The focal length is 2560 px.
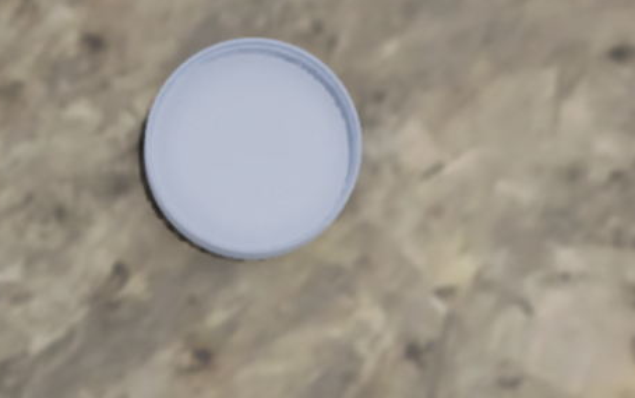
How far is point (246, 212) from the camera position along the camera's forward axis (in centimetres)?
81.1

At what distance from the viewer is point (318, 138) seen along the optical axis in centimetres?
81.8

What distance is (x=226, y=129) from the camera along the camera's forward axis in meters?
0.816

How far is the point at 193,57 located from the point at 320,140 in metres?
0.049

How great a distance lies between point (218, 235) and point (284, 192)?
0.025 metres

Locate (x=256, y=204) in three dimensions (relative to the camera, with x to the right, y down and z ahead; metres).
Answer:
(-0.019, 0.002, 0.812)

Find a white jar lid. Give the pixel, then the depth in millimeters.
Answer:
(265, 168), 814 millimeters

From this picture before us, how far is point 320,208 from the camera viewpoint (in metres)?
0.813

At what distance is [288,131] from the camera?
81.7cm

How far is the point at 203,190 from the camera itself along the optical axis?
31.95 inches

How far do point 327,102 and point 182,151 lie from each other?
4.9cm

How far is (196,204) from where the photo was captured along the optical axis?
810mm

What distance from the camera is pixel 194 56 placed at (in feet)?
2.651

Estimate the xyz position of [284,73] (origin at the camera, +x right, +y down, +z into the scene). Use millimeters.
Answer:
(-11, -40, 821)
